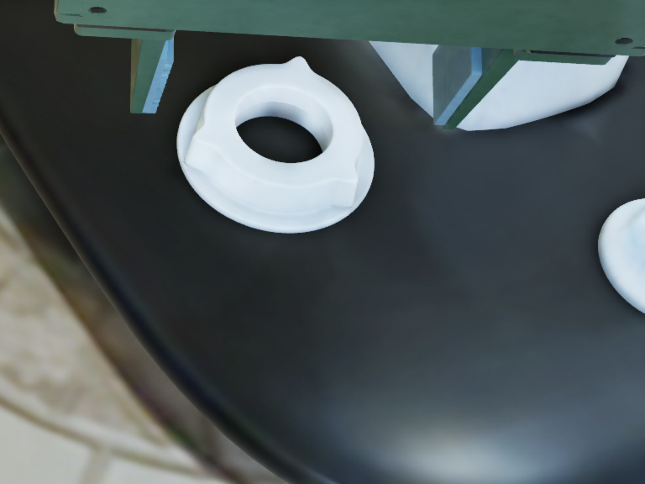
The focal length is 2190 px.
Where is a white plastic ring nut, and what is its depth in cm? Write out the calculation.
Location: (315, 199)
Edges: (195, 191), (356, 111)
Size in pixels = √((356 - 195)² + (191 - 111)²) = 180 px
Physical size ≈ 6.1 cm
Depth = focal length · physical size / size in pixels = 2190 · 6.1 / 180 = 74.2 cm
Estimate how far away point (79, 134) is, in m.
0.72
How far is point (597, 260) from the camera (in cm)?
72.4
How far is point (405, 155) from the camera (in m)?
0.73
